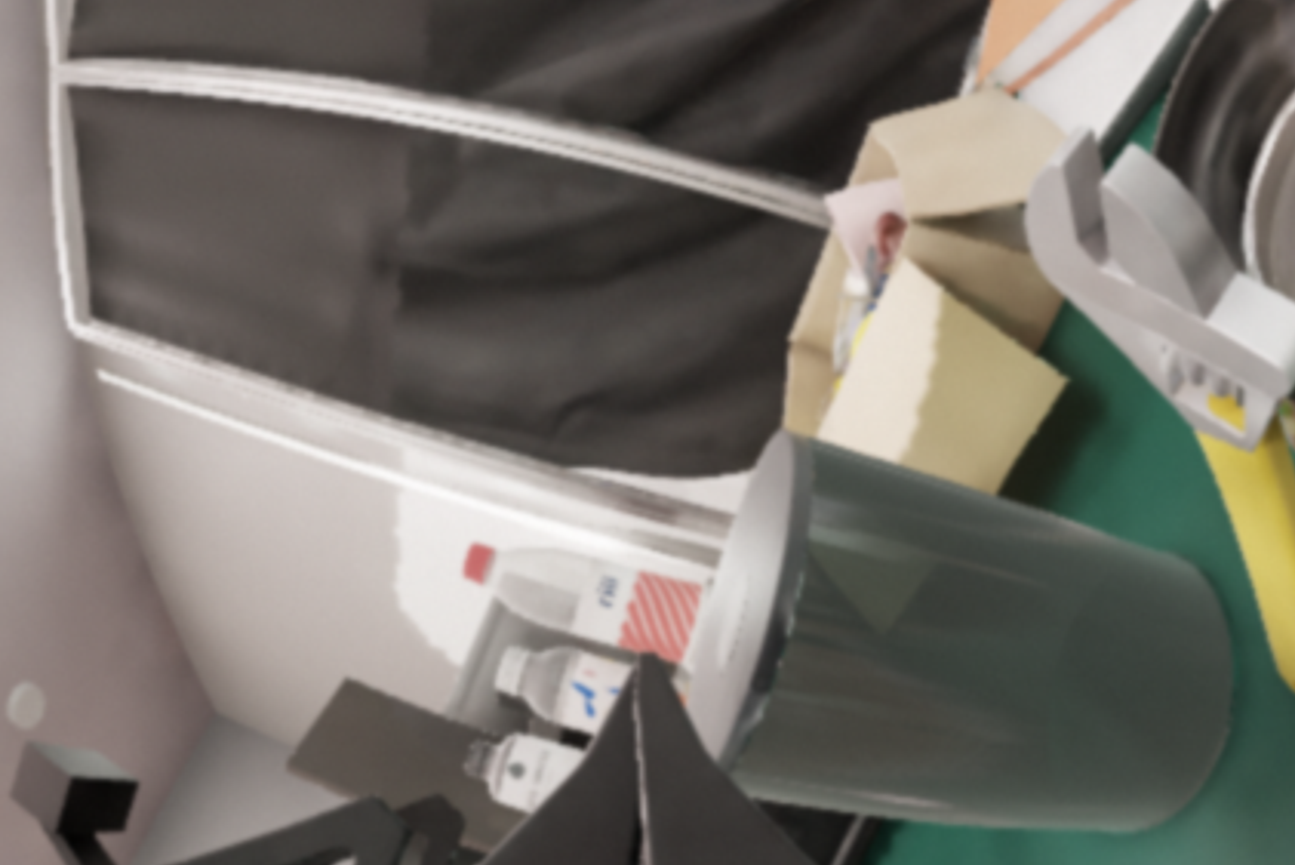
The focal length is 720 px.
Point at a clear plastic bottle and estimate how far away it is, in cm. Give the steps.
Pixel: (632, 617)
Endpoints: (573, 634), (593, 557)
Size in pixels = √((593 - 573)² + (634 - 557)²) = 80 px
Real size ≈ 6.0 cm
Distance from the camera = focal length × real size / size in pixels = 720 × 6.0 / 80 = 54.0 cm
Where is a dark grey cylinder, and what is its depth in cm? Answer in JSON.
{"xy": [973, 666], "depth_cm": 18.7}
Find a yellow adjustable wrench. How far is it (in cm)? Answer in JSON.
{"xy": [1121, 260], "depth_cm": 9.3}
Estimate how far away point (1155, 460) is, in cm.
28.2
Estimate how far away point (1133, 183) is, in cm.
8.1
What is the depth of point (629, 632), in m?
0.51
